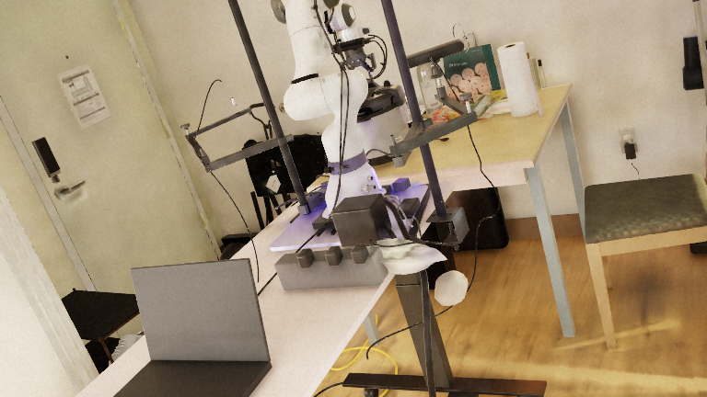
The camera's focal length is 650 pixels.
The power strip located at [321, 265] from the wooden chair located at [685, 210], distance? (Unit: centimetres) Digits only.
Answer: 132
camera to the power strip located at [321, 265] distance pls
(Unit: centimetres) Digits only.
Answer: 157
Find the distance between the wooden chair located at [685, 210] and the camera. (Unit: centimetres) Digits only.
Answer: 216
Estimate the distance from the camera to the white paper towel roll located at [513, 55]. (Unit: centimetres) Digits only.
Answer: 254
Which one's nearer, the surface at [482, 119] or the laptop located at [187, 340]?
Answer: laptop located at [187, 340]
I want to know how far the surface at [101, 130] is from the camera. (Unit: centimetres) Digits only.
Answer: 346
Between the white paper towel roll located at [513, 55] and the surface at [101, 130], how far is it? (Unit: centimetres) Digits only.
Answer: 217
